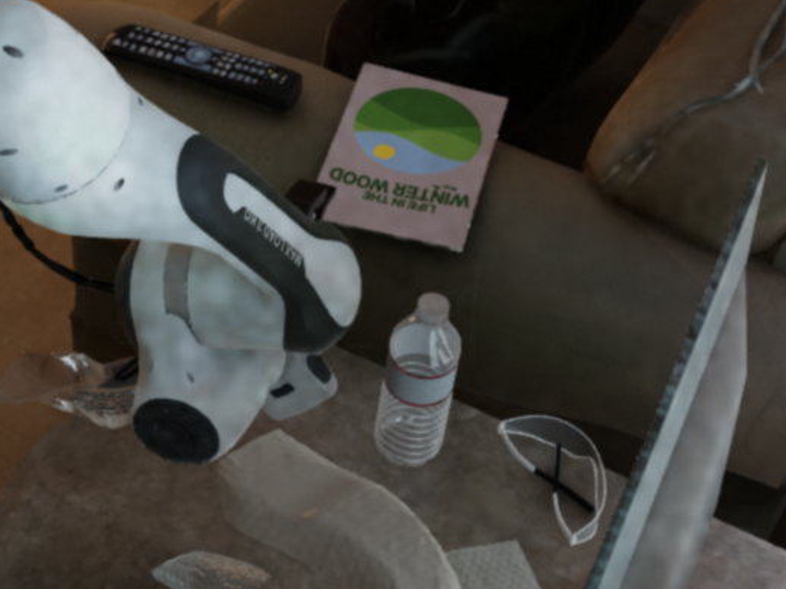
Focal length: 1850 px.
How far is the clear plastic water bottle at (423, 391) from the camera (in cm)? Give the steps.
Actual size ≈ 6.4 cm
Endpoints: (382, 384), (451, 397)
Size in pixels = √((451 - 382)² + (397 - 384)²) = 70 px
Distance = focal length · actual size / size in pixels = 1850 · 6.4 / 70 = 169.1 cm
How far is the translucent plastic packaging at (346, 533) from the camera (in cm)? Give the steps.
Actual size ≈ 9.4 cm
Endpoints: (315, 572), (385, 488)
Size in pixels = √((385 - 315)² + (572 - 488)²) = 109 px
Distance = focal length · actual size / size in pixels = 1850 · 9.4 / 109 = 159.5 cm
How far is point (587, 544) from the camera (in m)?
1.676
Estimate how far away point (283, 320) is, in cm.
134.9
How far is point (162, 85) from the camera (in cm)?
185.7
